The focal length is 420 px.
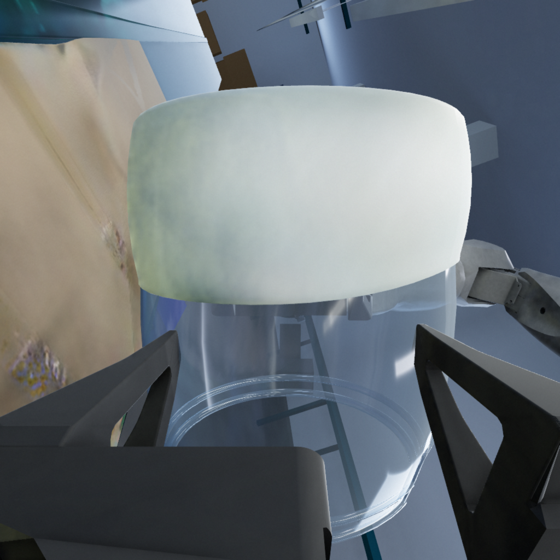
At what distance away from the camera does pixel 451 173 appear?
6.05 inches

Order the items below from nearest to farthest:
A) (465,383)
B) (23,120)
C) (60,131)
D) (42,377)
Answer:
(465,383)
(42,377)
(23,120)
(60,131)

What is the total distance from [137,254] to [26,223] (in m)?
0.296

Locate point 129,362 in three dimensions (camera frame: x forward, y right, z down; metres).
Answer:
(0.123, -0.045, 0.024)

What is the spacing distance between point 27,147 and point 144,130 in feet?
1.221

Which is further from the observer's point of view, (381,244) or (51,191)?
(51,191)

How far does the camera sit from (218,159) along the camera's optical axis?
0.137 m

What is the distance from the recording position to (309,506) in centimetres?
7.1

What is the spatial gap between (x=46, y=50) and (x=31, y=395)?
493 mm

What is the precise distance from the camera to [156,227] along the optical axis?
0.509 ft

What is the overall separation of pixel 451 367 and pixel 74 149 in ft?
1.881

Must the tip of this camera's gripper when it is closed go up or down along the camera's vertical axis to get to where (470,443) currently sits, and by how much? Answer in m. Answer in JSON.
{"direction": "down", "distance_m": 0.029}

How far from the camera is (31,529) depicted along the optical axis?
2.84 inches

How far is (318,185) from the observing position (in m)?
0.133

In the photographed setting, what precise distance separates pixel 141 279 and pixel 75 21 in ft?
2.509

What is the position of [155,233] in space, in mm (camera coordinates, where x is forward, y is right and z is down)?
(156, -47, -17)

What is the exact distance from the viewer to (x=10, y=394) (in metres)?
0.313

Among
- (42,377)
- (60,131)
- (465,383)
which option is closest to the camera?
(465,383)

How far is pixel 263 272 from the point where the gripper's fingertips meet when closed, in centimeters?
3.6

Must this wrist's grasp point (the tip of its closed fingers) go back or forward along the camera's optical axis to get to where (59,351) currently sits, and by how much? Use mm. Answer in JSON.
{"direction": "forward", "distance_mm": 221}

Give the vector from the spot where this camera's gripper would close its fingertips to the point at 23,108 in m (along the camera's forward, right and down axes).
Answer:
(0.305, -0.294, -0.216)

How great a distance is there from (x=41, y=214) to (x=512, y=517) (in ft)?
1.529

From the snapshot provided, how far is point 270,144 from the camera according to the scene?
5.22 inches

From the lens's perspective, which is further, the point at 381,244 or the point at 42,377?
the point at 42,377

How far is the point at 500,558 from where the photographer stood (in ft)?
0.342

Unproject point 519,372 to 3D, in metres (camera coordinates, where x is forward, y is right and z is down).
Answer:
(0.107, 0.062, 0.024)

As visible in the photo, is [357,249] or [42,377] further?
[42,377]
